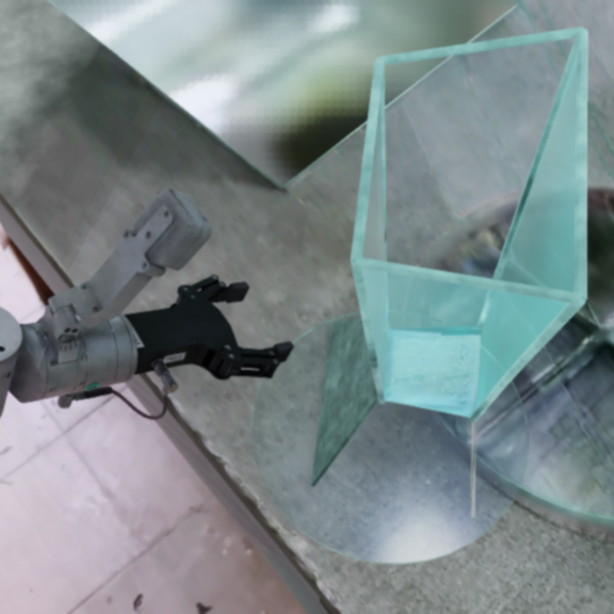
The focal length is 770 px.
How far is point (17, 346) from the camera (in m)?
0.51
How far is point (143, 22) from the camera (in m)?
1.01
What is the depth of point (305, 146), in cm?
85.1
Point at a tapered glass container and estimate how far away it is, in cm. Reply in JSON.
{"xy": [463, 179], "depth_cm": 48.8}
